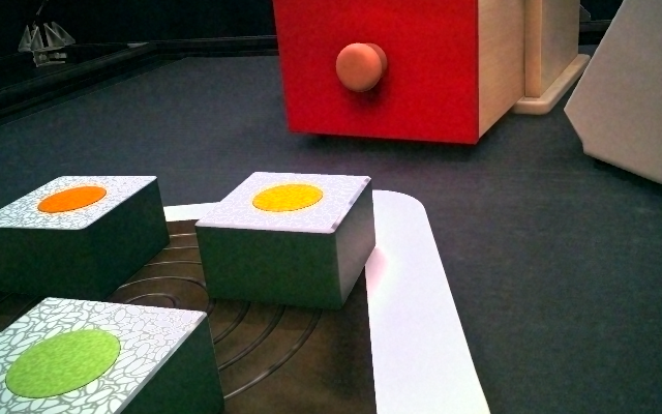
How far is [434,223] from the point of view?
27.5cm

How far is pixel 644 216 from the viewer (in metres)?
0.261

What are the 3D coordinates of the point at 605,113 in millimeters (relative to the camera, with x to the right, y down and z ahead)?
(126, -43, 297)

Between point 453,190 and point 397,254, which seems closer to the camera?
point 397,254

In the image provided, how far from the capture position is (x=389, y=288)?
0.164 m

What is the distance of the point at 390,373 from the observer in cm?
13.3

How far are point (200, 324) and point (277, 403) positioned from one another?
0.079 feet

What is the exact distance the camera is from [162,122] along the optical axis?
18.79 inches

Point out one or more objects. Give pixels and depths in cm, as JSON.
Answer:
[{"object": "sushi slice", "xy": [52, 259], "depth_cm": 16.8}]

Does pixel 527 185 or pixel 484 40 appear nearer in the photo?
pixel 527 185

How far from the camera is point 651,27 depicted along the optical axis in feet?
0.858

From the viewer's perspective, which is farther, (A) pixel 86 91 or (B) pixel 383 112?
(A) pixel 86 91

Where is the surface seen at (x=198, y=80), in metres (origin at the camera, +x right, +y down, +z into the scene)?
(-0.126, -0.120, 0.614)

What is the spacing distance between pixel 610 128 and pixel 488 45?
0.078m

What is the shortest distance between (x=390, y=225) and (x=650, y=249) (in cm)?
10.6

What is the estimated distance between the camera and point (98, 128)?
0.478 m

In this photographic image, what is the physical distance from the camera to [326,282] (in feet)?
0.502

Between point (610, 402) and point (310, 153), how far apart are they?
0.241 m
